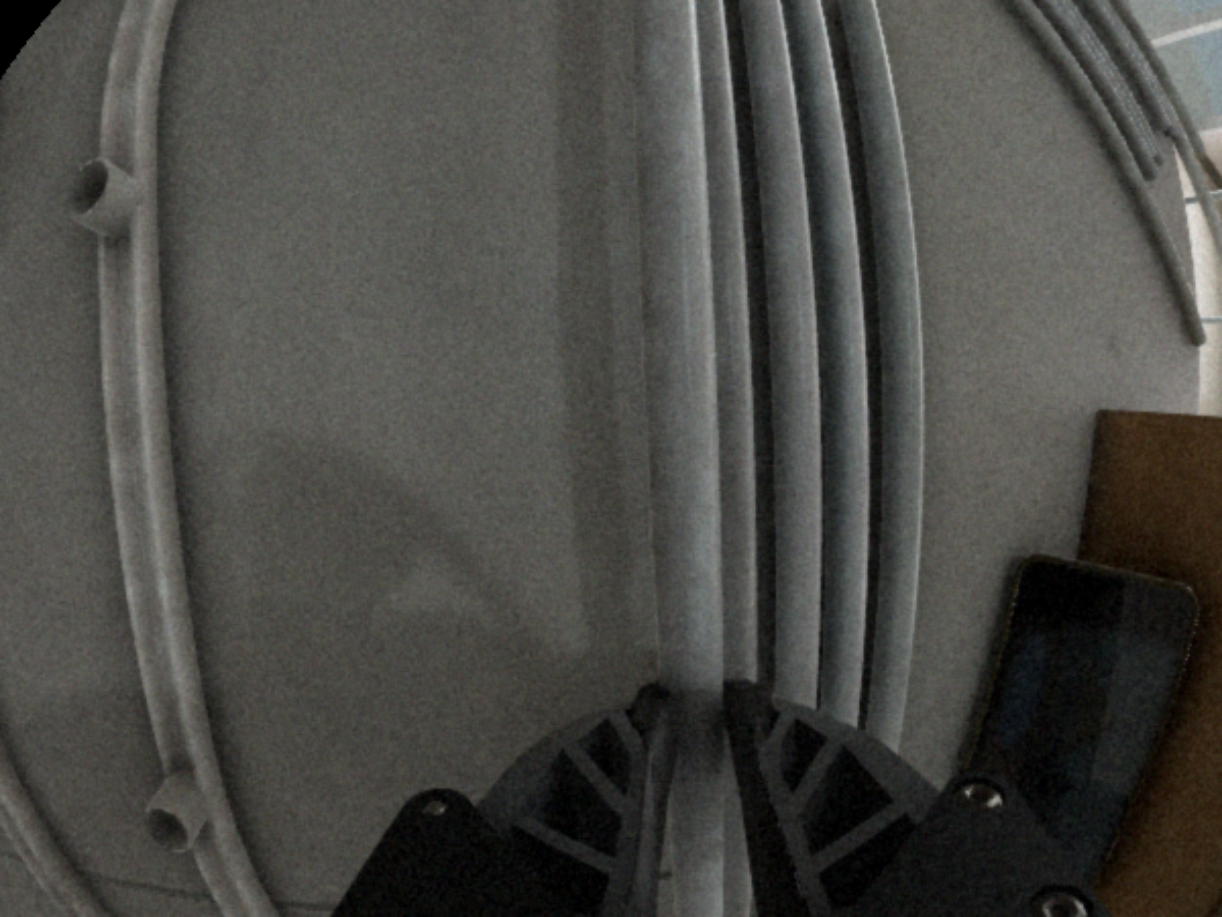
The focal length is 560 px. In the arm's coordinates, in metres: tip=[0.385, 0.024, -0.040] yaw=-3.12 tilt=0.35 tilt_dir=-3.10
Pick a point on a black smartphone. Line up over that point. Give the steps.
Black smartphone: pixel (1092, 691)
Where the gripper would land: (650, 662)
Offset right in the picture ≈ 0.156 m
Offset up in the picture ≈ -0.034 m
Picture right, in the arm's axes = (cos(yaw), sin(yaw)) = (cos(-3.12), sin(-3.12)) = (-1.000, -0.022)
Picture up, in the arm's axes = (-sin(yaw), cos(yaw)) = (0.022, -1.000)
Move = offset right × picture right + offset up × picture up = 0.156 × (-1.000, -0.022) + (-0.034) × (0.022, -1.000) = (-0.157, 0.031) m
Target = tip + move = (0.385, 0.024) + (-0.157, 0.031) = (0.228, 0.055) m
Length of the move = √((-0.157)² + 0.031²) = 0.160 m
Lined up before the move (within 0.02 m)? 0.160 ≥ 0.02, so no
